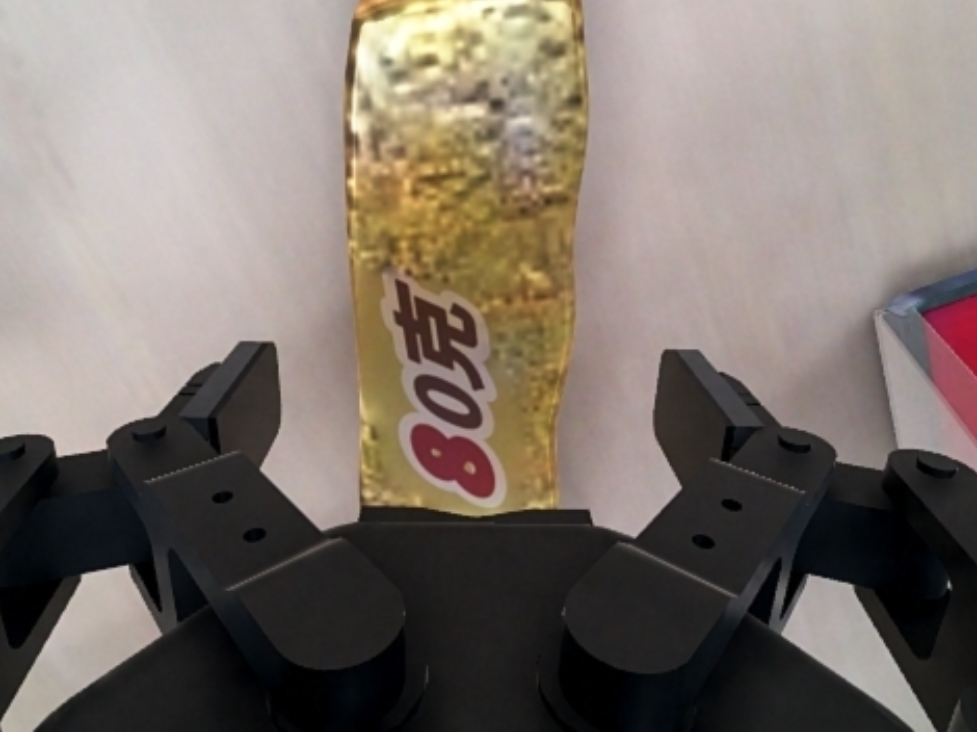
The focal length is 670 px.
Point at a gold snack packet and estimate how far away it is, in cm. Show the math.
Pixel: (454, 86)
Edge pixels: (345, 207), (577, 207)
Size in the image = 577 - 345 = 232 px
True size ~ 5.6 cm
Depth = focal length * true size / size in the image = 670 * 5.6 / 232 = 16.2 cm
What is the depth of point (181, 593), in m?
0.085
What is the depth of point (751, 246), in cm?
21.0
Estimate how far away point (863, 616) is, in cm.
26.1
